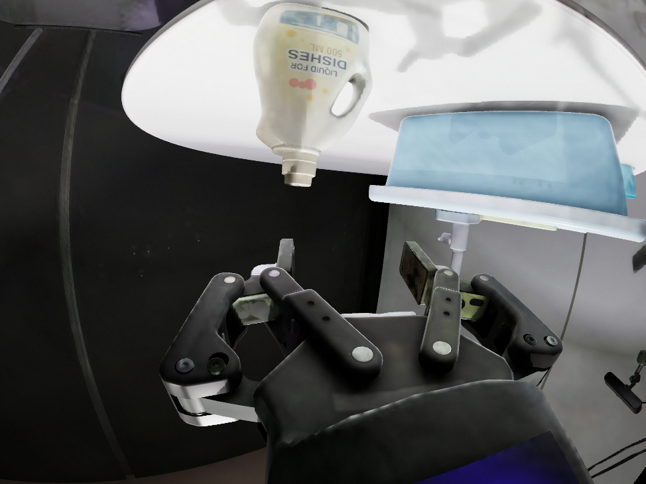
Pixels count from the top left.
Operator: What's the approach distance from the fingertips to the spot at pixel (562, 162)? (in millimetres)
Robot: roughly 8 millimeters
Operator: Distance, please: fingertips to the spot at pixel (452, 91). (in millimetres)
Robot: roughly 160 millimeters
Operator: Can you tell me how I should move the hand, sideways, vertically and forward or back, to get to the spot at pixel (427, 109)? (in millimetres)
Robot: 98 millimeters right, 94 millimeters up and 120 millimeters forward
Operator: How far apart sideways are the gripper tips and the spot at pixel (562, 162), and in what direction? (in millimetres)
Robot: 177 millimeters right
